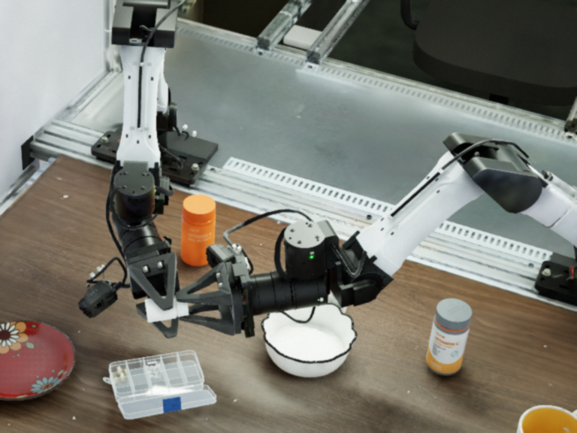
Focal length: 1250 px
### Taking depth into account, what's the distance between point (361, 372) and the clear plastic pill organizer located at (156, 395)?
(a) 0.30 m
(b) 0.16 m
a

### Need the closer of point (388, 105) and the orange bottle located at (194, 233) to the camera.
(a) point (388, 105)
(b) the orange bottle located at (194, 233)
b

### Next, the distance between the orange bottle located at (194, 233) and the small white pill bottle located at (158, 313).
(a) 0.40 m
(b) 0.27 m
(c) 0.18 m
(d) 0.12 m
b

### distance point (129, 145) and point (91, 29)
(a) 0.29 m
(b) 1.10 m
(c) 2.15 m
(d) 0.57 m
d

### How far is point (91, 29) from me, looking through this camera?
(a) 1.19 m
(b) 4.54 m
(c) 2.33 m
c

